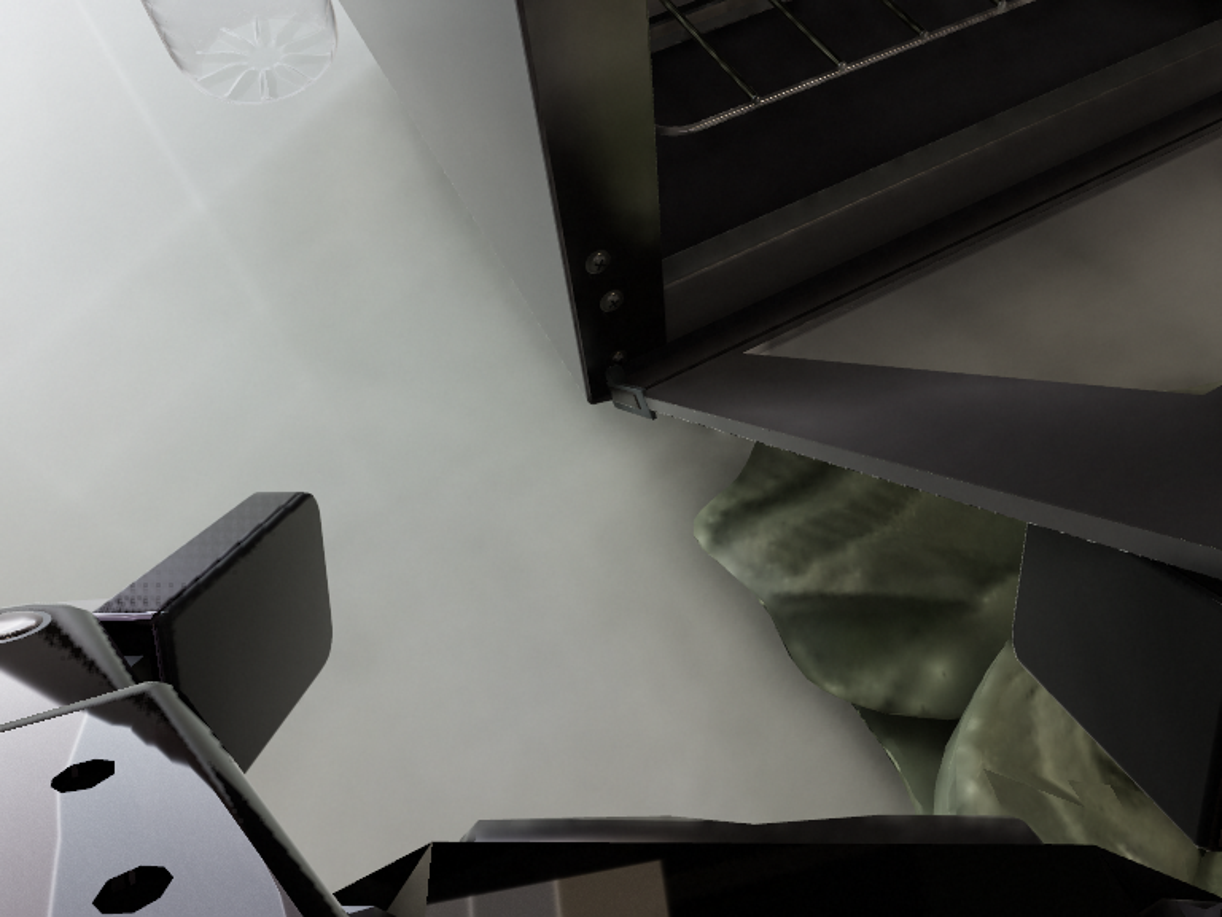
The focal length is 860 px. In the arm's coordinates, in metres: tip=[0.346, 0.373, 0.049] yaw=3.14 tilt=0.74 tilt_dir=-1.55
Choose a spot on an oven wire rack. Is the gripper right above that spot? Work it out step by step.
Oven wire rack: pixel (890, 3)
Where the gripper would land: (652, 716)
Error right in the picture ≈ 0.061 m
Error up in the picture ≈ 0.154 m
Picture right, in the arm's axes = (cos(yaw), sin(yaw)) = (cos(3.14), sin(3.14)) = (-1.000, 0.002)
Picture up, in the arm's axes = (-sin(yaw), cos(yaw)) = (-0.002, -1.000)
Move = error right × picture right + error up × picture up = 0.061 × (-1.000, 0.002) + 0.154 × (-0.002, -1.000) = (-0.061, -0.154) m
Goal = tip + move = (0.346, 0.373) + (-0.061, -0.154) = (0.285, 0.219) m
Distance to move = √((-0.061)² + (-0.154)²) = 0.166 m
Lined up (within 0.02 m)? 0.166 ≥ 0.02, so no
